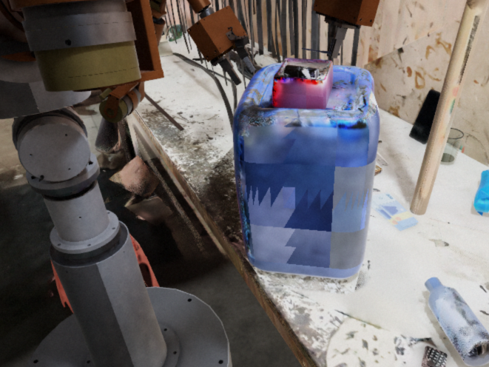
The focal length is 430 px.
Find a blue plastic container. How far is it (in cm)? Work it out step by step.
Pixel: (322, 172)
Edges: (233, 161), (374, 175)
Size in pixels = sqrt((374 - 233)^2 + (175 - 161)^2) = 142 px
True size: about 23.5 cm
Distance from the camera = focal length * true size / size in pixels = 430 * 23.5 / 142 = 71.2 cm
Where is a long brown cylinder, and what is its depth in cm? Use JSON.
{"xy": [447, 103], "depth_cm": 87.0}
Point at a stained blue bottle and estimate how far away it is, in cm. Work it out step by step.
Pixel: (463, 338)
Edges: (430, 278), (486, 363)
Size in pixels = sqrt((486 - 430)^2 + (363 - 278)^2) = 102 px
True size: about 17.0 cm
Distance from the camera = focal length * true size / size in pixels = 430 * 17.0 / 102 = 71.7 cm
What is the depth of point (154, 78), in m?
0.37
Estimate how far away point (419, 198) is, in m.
1.00
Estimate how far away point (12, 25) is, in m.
0.37
